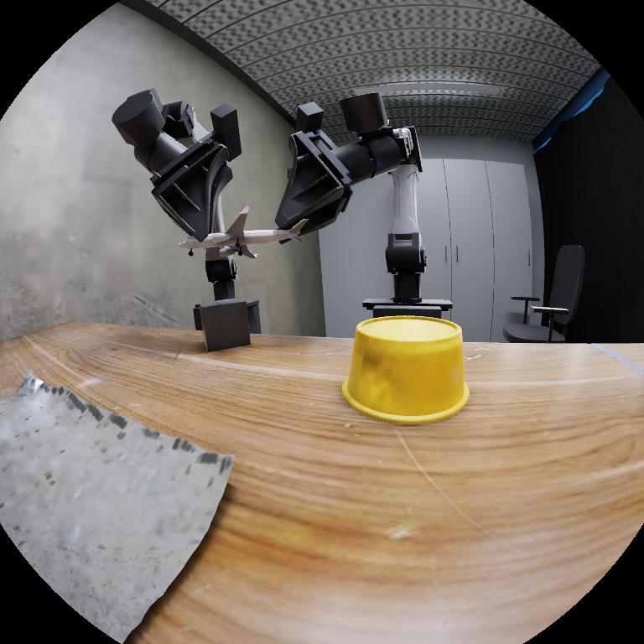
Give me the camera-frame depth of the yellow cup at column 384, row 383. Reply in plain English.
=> Approximately 5.5 inches.
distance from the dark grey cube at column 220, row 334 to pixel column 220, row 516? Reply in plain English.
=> The distance is about 9.0 inches.
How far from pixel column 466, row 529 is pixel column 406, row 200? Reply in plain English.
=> Somewhere around 22.8 inches.
